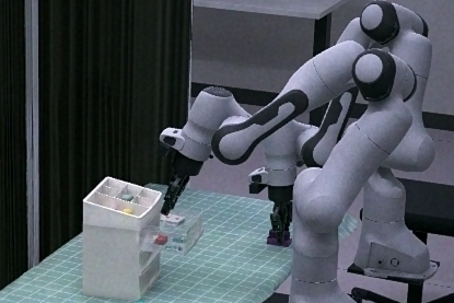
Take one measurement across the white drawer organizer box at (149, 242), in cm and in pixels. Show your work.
True size ~ 27.9 cm
Edge pixels: (83, 234), (192, 248)
Size in the image = sqrt((192 - 83)**2 + (248 - 234)**2) = 110 px
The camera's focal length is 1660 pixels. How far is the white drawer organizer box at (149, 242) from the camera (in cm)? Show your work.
Distance from the camera = focal length * true size / size in the image = 1660 * 27.9 / 110 = 421.0 cm
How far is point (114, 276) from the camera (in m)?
4.221
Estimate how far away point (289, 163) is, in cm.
451.5
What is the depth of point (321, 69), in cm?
392.5
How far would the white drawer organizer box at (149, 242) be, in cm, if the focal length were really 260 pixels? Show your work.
Distance from the camera = focal length * true size / size in the image = 260 * 27.9 / 110 = 65.9 cm
